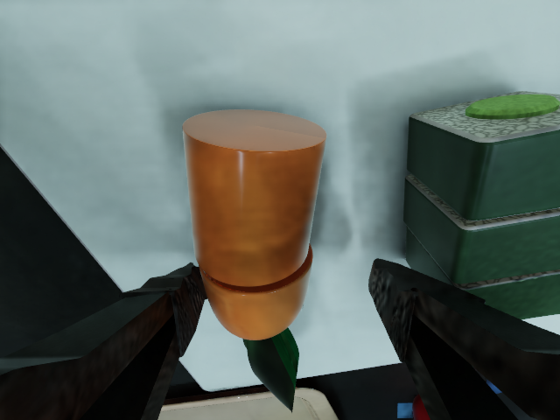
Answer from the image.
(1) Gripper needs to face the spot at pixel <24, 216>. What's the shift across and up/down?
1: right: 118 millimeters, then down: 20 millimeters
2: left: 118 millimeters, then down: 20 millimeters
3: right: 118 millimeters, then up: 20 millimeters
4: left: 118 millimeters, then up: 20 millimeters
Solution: 4
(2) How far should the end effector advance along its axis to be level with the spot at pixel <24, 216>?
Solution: 17 millimeters
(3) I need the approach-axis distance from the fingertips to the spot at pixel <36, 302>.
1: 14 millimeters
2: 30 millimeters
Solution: 2
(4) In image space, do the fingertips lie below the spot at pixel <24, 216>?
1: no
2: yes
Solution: 2
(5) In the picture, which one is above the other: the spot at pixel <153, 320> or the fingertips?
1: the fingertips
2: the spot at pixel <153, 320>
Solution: 1
